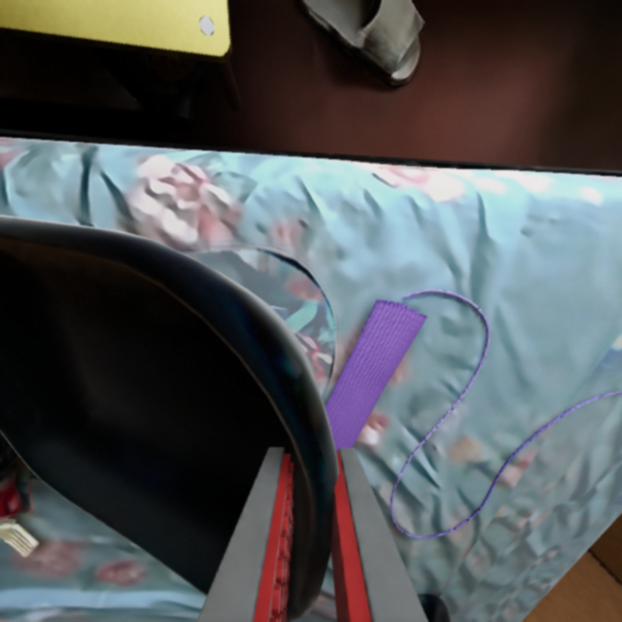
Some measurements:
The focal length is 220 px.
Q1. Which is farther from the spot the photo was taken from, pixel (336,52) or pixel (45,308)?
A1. pixel (336,52)

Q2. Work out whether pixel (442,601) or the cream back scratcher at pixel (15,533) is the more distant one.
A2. pixel (442,601)

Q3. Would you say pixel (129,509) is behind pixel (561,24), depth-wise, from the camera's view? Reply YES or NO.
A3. NO

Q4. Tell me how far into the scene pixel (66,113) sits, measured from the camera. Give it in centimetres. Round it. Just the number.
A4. 41

